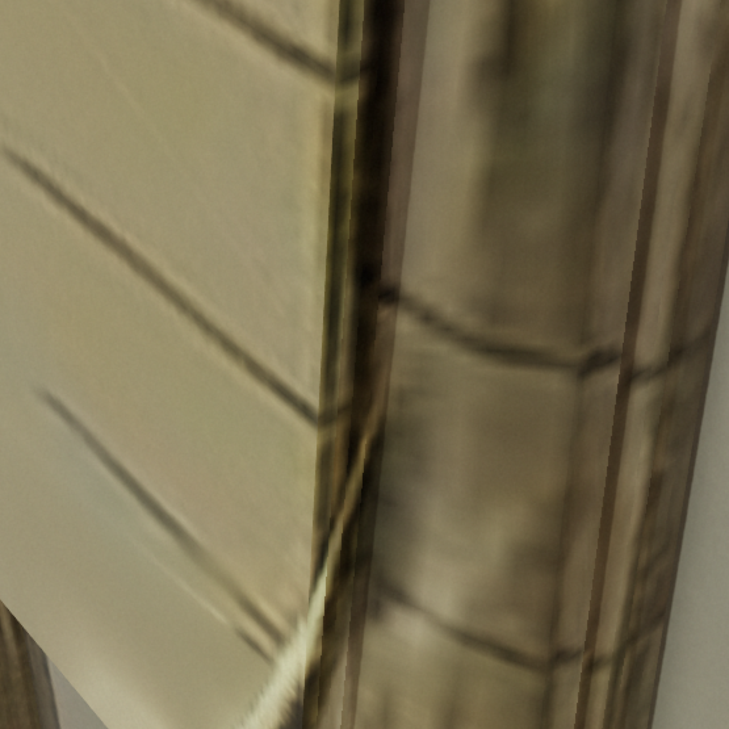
For my depth test, please say which of the point at (533, 244) and the point at (19, 265) is the farther object.
A) the point at (533, 244) B) the point at (19, 265)
B
Farther one, the point at (129, 528) or the point at (386, 163)?
A) the point at (129, 528) B) the point at (386, 163)
A
How far away does the point at (507, 3) sit from the point where this was shot?
A) 0.384 m B) 0.175 m
B
